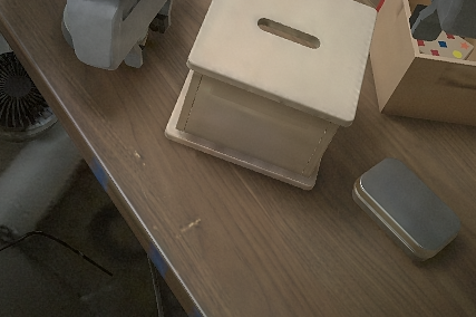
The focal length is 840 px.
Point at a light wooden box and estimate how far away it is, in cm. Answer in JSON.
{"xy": [241, 92], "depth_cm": 72.7}
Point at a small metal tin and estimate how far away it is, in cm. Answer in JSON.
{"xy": [356, 199], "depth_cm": 79.4}
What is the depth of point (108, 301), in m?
1.624
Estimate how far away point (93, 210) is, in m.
1.737
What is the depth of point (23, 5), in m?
0.851
